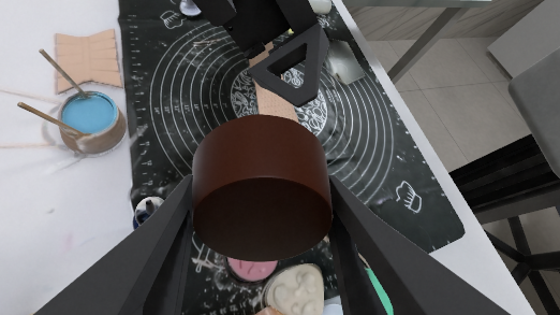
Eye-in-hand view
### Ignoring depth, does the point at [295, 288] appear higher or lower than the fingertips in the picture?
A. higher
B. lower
B. lower

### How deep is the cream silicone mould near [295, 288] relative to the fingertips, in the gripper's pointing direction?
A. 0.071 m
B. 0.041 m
B. 0.041 m

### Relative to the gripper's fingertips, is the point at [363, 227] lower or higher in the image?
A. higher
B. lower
B. lower

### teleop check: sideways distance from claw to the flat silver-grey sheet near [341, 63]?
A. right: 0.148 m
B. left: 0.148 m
A. right: 0.148 m

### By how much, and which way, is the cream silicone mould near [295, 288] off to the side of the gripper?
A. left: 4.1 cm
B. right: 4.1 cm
B. right: 4.1 cm

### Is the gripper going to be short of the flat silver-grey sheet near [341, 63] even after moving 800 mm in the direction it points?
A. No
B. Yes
A. No

